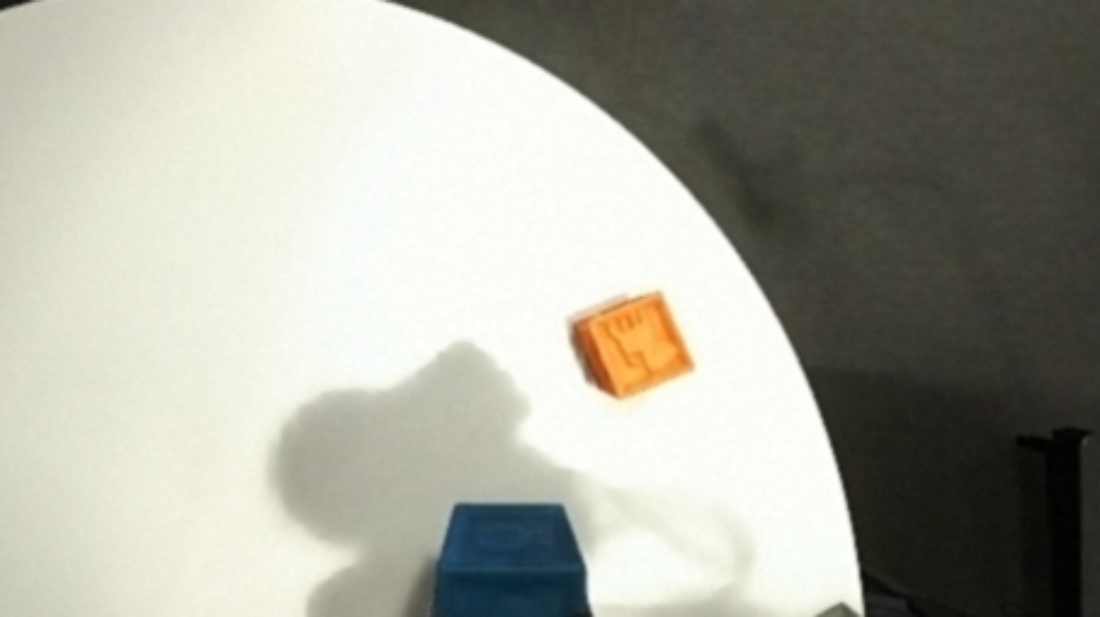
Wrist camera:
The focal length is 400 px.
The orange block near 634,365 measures 2.7 in across.
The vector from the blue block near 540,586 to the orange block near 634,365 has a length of 5.6 in.
